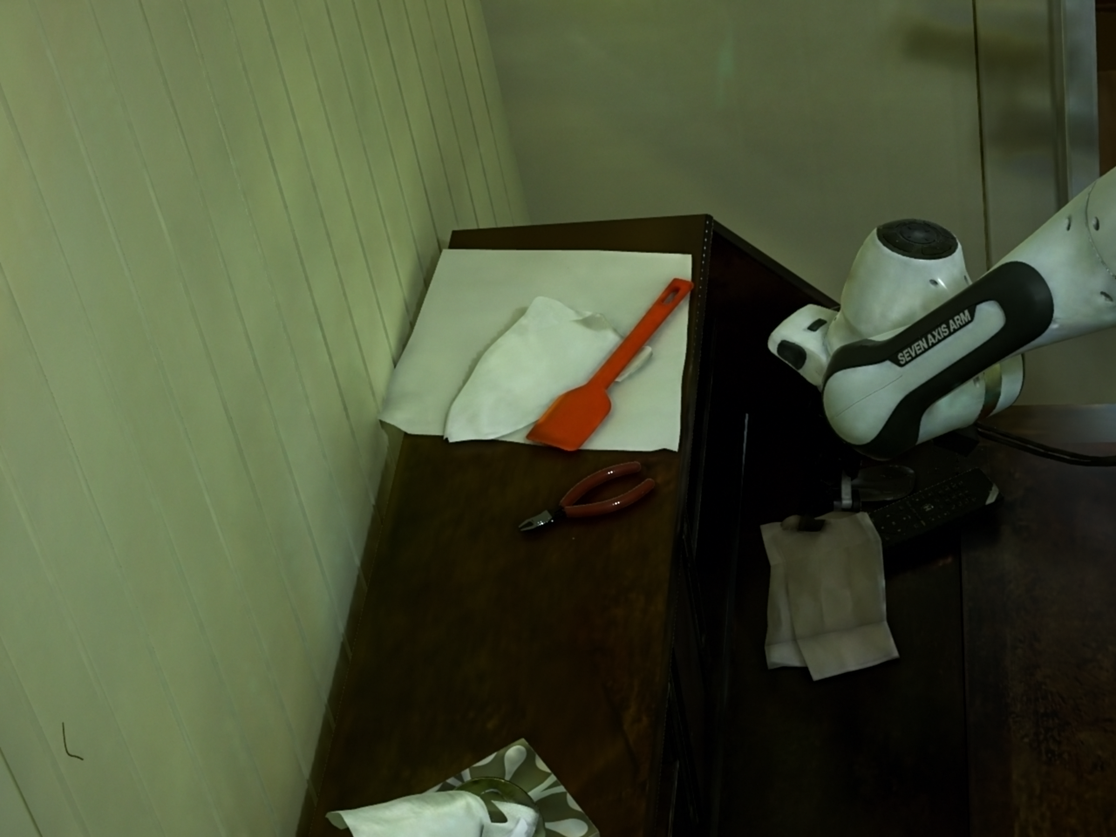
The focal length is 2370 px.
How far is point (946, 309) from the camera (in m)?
1.838
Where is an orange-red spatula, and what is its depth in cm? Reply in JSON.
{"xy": [571, 416], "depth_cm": 217.8}
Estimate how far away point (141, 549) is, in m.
1.603
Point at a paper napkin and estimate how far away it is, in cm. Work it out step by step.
Pixel: (827, 578)
Opposite edges: (813, 531), (835, 674)
Size in pixels = √((835 - 813)² + (674 - 531)²) = 145 px
Real size ≈ 13.8 cm
Distance from the camera = focal length · real size / size in pixels = 2370 · 13.8 / 145 = 225.6 cm
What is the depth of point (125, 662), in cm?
156.0
